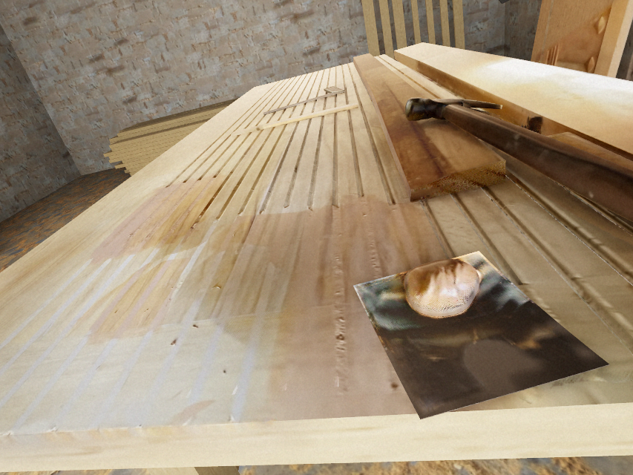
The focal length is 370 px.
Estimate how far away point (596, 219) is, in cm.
28.1
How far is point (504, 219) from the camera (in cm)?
31.1
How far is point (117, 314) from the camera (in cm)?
32.6
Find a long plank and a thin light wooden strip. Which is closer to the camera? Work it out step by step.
Long plank: at (444, 145), depth ~ 43.2 cm
Thin light wooden strip: at (260, 128), depth ~ 90.4 cm
Depths: 43.2 < 90.4
Answer: long plank
